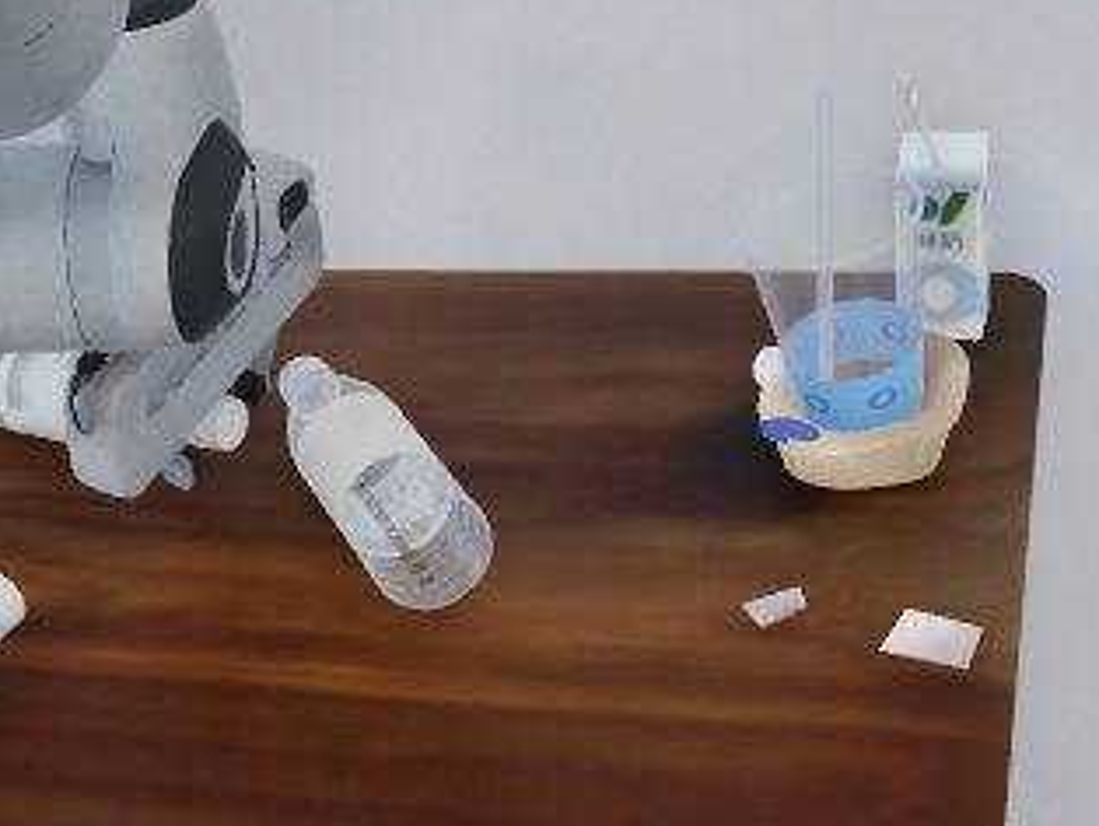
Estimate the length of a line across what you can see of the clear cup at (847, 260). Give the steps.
Real size ~ 8.4 cm
Endpoints: (749, 260), (919, 260)
Size in pixels = 919 - 749 = 170 px
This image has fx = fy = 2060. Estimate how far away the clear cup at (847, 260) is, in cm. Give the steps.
Distance = focal length * real size / size in pixels = 2060 * 8.4 / 170 = 101.8 cm
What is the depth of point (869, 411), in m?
1.061
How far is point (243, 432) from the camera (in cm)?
117.1
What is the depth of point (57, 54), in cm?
70.1
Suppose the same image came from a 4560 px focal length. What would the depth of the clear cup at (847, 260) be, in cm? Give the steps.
Distance = focal length * real size / size in pixels = 4560 * 8.4 / 170 = 225.3 cm
